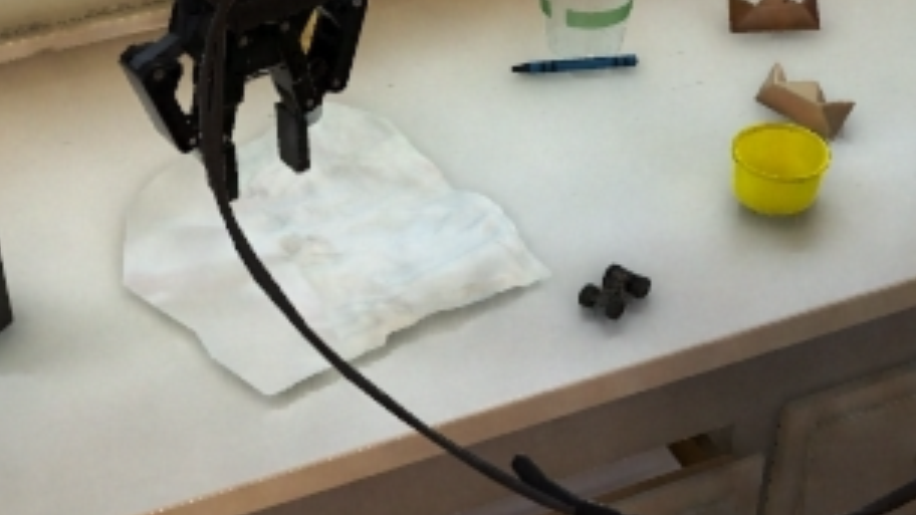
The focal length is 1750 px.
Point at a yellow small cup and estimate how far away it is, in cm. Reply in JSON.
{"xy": [784, 164], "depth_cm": 109.5}
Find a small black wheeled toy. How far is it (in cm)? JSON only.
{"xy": [637, 284], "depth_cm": 100.1}
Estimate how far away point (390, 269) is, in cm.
102.6
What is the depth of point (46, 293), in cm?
102.1
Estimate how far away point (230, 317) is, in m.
0.99
